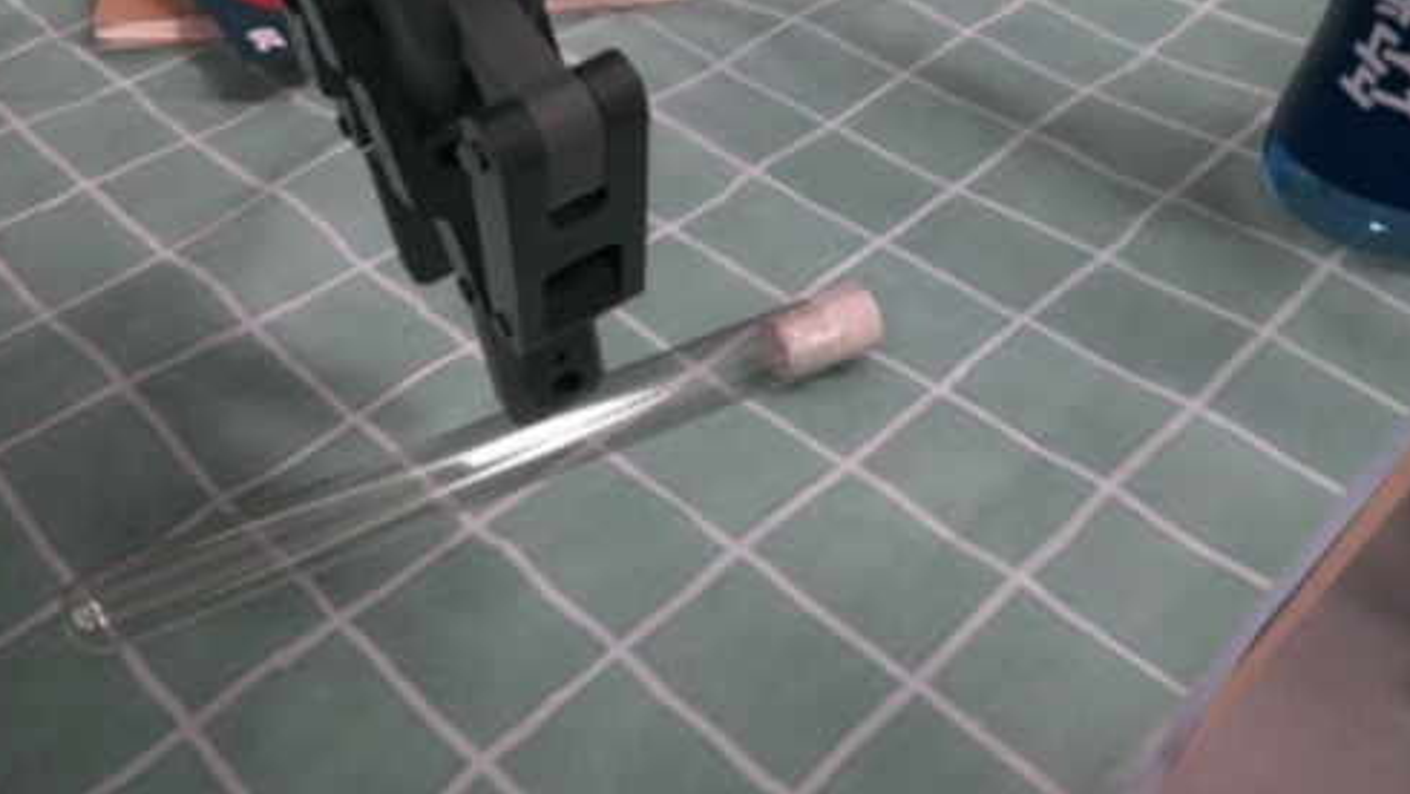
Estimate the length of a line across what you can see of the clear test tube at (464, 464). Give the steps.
True span ≈ 19.5 cm
Edge pixels: (63, 625), (828, 320)
Apparent span = sqrt((828 - 63)^2 + (625 - 320)^2) = 824 px
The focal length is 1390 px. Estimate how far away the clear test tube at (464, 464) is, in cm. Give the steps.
Distance = focal length * true span / apparent span = 1390 * 19.5 / 824 = 32.9 cm
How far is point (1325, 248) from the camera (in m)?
0.400
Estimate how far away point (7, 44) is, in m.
0.516
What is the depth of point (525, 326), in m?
0.227
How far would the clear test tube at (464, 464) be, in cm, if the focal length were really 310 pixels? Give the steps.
Distance = focal length * true span / apparent span = 310 * 19.5 / 824 = 7.3 cm
